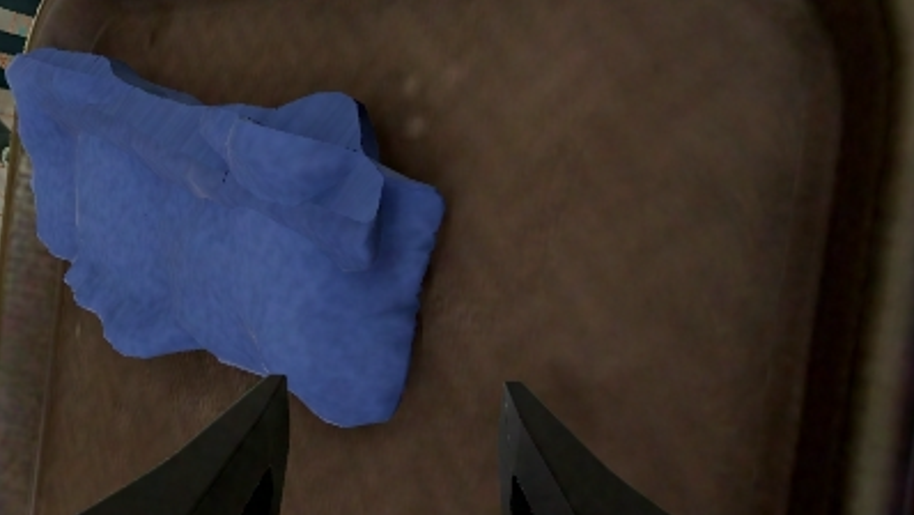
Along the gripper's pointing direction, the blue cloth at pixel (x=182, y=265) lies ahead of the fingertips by 7.9 centimetres.
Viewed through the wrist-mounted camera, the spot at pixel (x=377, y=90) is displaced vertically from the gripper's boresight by 2.8 centimetres up.
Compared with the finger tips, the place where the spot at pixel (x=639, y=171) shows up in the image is higher.
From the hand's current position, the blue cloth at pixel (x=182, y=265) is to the left.
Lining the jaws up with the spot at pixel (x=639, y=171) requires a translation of 4.8 centimetres right and 2.7 centimetres up.
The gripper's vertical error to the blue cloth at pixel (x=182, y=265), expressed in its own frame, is 1.9 centimetres down.
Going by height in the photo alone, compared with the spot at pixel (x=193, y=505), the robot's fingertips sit higher.
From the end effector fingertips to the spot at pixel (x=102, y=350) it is 19.8 centimetres.
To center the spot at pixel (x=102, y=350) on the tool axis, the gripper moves 12.0 centimetres left and 8.9 centimetres down.
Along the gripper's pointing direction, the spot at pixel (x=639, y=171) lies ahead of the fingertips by 3.9 centimetres.
